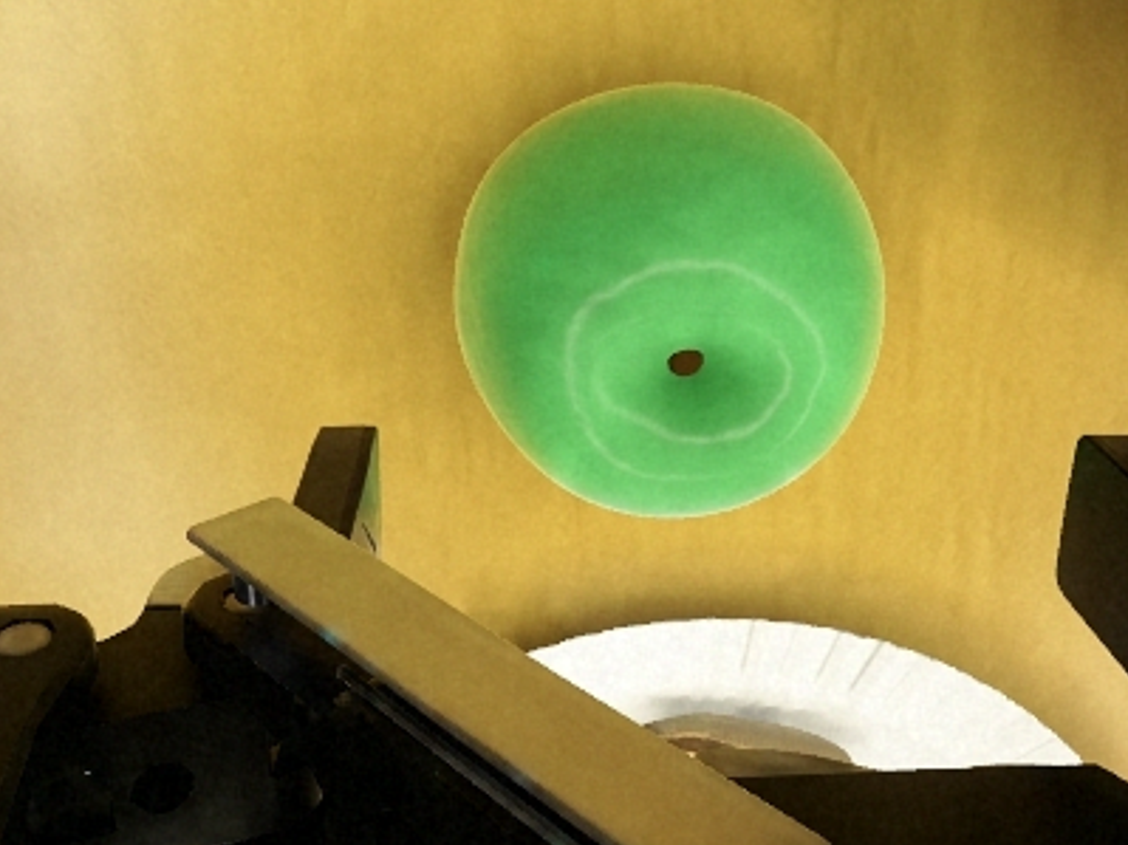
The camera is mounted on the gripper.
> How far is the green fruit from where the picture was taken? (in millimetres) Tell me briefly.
The green fruit lies at roughly 195mm from the camera.
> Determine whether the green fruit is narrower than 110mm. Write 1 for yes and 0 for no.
1
